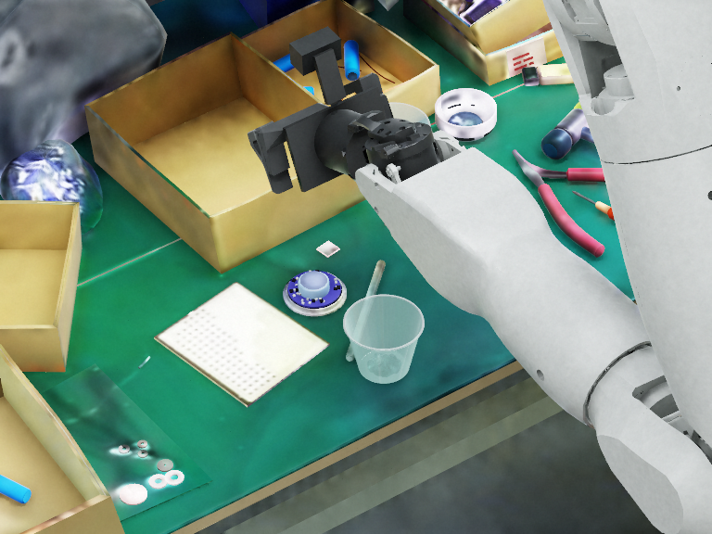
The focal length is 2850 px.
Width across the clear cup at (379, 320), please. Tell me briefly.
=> Just about 7 centimetres.
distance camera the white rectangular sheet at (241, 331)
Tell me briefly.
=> Around 276 centimetres.
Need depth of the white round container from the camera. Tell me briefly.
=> Approximately 301 centimetres.
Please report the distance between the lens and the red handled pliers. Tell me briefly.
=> 288 centimetres, roughly.
